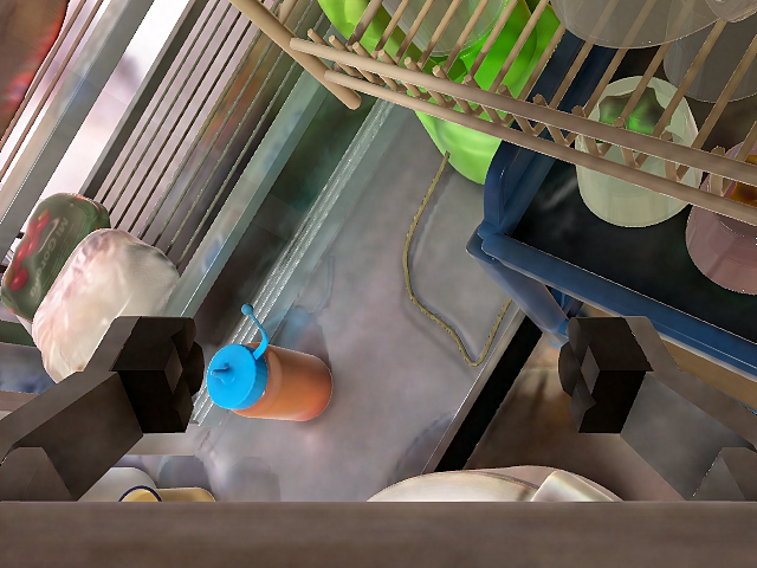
> How far off are the gripper fingertips from point <594, 75>? Give it in inches.
10.9 inches
> In this image, how far are the gripper's fingertips from the orange bottle @ <293, 376>? Give it in inches.
16.9 inches
> How far do the fingertips need to slide left or right to match up with the wire dish rack @ <644, 143>? Give it in inches.
3.1 inches right
